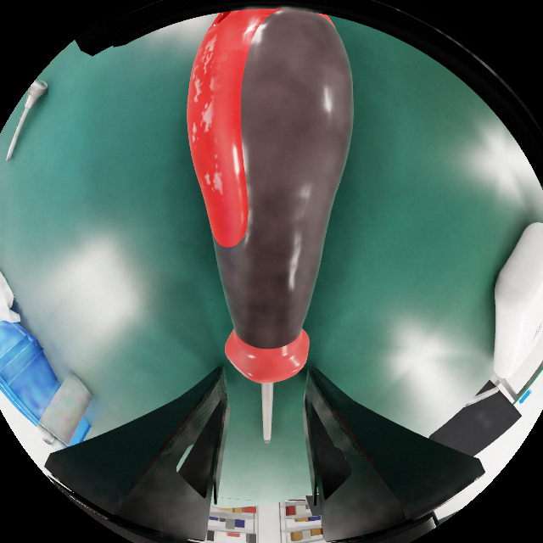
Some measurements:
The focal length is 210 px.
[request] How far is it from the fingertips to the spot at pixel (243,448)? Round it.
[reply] 0.11 m in a straight line.
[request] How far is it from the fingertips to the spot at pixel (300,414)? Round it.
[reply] 0.05 m in a straight line.
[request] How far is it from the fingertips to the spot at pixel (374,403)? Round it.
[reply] 0.08 m in a straight line.
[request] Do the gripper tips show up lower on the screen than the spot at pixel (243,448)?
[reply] No.
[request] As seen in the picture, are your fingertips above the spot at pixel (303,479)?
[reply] Yes.
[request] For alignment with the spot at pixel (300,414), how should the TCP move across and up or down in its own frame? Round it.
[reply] Move 0.02 m to the right and 0.04 m down.
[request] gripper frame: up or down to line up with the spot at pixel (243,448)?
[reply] In the gripper's own frame, pointing straight at the spot at pixel (243,448) requires the gripper to move down.
